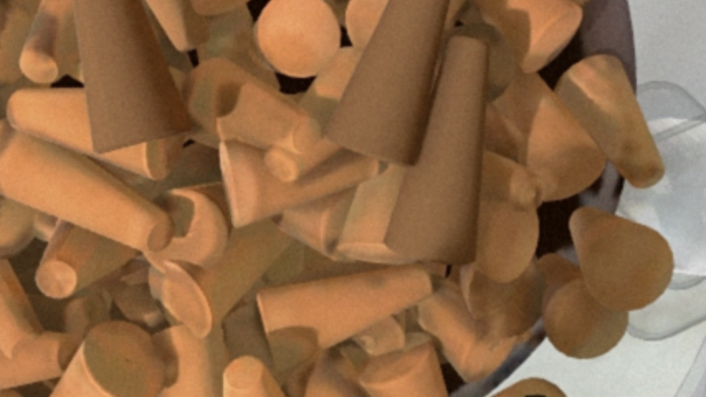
The straight-line distance between the brown cone @ 138,83 and the spot at pixel 538,81 is eight centimetres.
Looking through the camera, the brown cone @ 138,83 is about fourteen centimetres away.
The estimated depth of the spot at pixel 538,81 from the camera is seventeen centimetres.
Comparing how far the spot at pixel 599,52 and the spot at pixel 65,293 are from the camera, the nearer is the spot at pixel 65,293.
